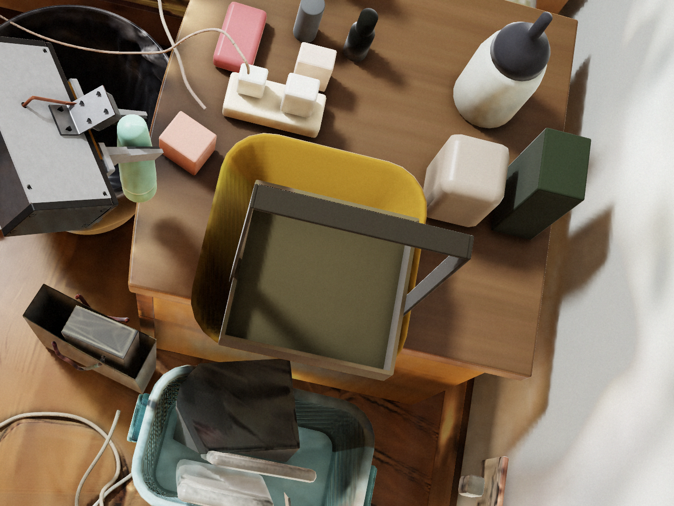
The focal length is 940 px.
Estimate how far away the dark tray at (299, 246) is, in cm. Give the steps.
True size ≈ 18.0 cm
Edge pixels: (233, 261), (416, 305)
Size in the image = √((416 − 233)² + (305 − 261)²) = 188 px
Depth = focal length × true size ÷ size in the image = 940 × 18.0 ÷ 188 = 90.0 cm
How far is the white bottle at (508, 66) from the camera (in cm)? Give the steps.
True size ≈ 7.8 cm
Edge pixels: (479, 46), (538, 86)
Size in the image = √((538 − 479)² + (86 − 46)²) = 71 px
Depth = focal length × true size ÷ size in the image = 940 × 7.8 ÷ 71 = 103.3 cm
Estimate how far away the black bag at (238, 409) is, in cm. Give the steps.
True size ≈ 12.1 cm
Edge pixels: (235, 452), (243, 360)
Size in the image = √((243 − 235)² + (452 − 360)²) = 92 px
Depth = focal length × true size ÷ size in the image = 940 × 12.1 ÷ 92 = 123.6 cm
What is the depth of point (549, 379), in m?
1.105
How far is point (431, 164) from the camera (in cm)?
105.3
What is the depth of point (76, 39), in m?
1.297
